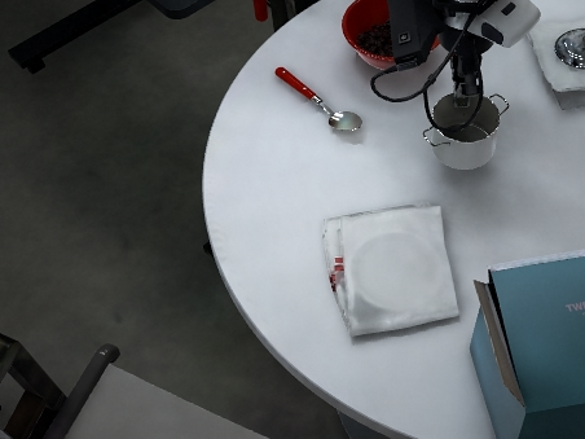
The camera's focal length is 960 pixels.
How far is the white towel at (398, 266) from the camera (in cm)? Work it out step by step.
True size ≈ 15.6 cm
Opposite edges: (330, 279), (447, 258)
Size in pixels = √((447 - 330)² + (279 - 258)²) = 119 px
Distance = focal length · true size / size in pixels = 960 · 15.6 / 119 = 125.8 cm
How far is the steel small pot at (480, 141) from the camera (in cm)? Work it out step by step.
True size ≈ 9.9 cm
Opposite edges: (436, 157), (499, 121)
Size in pixels = √((499 - 436)² + (157 - 121)²) = 73 px
Distance = focal length · true size / size in pixels = 960 · 9.9 / 73 = 130.2 cm
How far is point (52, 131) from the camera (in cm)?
244.3
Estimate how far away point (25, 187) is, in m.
2.334
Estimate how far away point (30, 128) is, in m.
2.452
